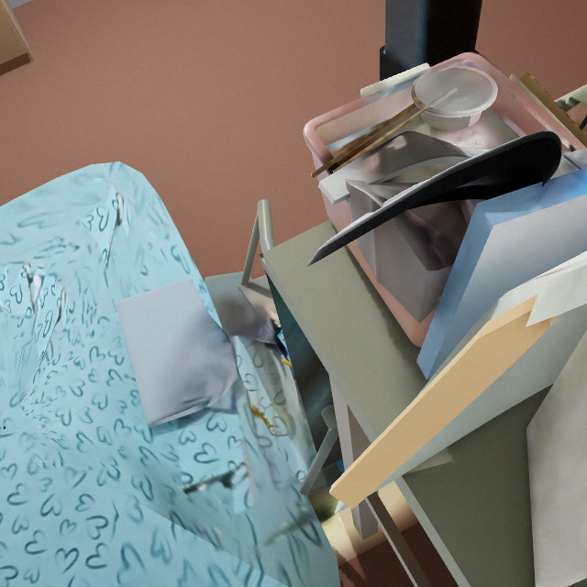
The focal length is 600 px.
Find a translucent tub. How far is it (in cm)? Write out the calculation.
Pixel: (457, 107)
Opposite edges: (417, 106), (497, 88)
Apparent span = √((497 - 417)² + (106 - 88)²) = 82 px
True span ≈ 8.2 cm
Depth = focal length · true span / apparent span = 600 · 8.2 / 82 = 60.0 cm
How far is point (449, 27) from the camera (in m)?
1.161
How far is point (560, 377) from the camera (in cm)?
46.1
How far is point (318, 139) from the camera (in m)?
0.623
